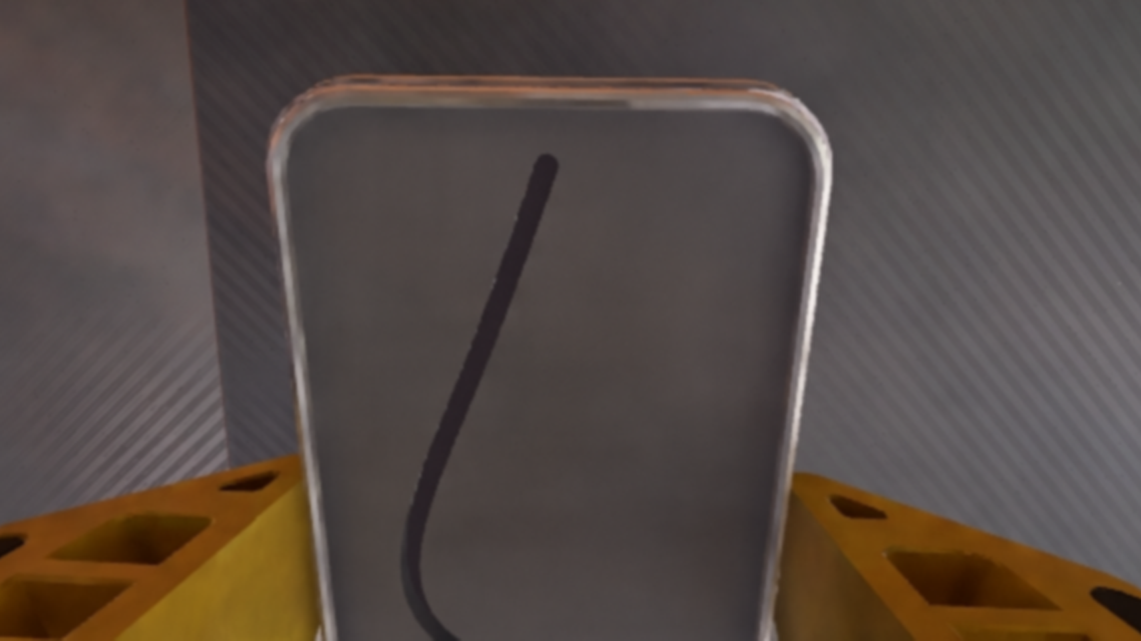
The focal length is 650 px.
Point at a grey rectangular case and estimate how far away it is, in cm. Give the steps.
Location: (570, 255)
Opposite edges: (289, 358), (807, 358)
Span in the image = 807 - 289 = 518 px
True span ~ 5.9 cm
Distance from the camera = focal length * true span / span in the image = 650 * 5.9 / 518 = 7.4 cm
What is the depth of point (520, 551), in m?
0.08
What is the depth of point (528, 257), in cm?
7.2
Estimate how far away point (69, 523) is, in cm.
6.8
